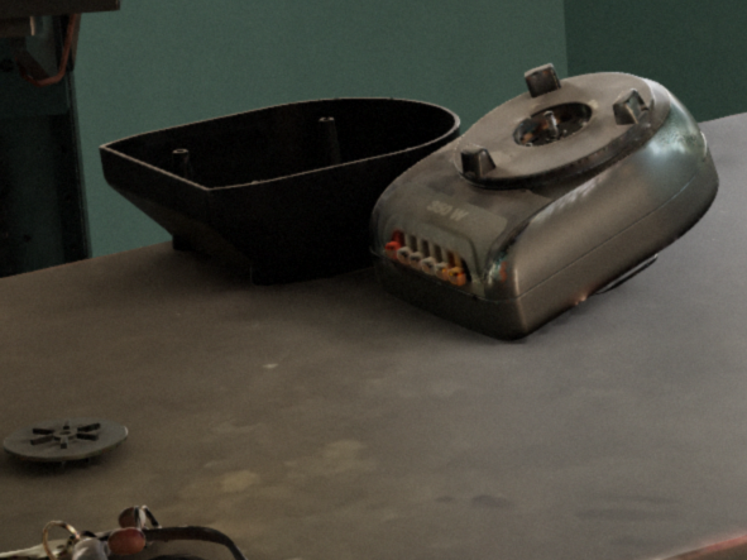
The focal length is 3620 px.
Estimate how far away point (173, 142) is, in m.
2.059
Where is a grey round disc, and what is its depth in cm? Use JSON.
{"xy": [97, 441], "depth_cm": 170.9}
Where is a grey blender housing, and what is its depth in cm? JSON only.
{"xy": [549, 172], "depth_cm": 186.1}
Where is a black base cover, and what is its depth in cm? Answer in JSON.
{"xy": [293, 162], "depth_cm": 210.0}
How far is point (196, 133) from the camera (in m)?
2.065
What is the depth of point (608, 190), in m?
1.854
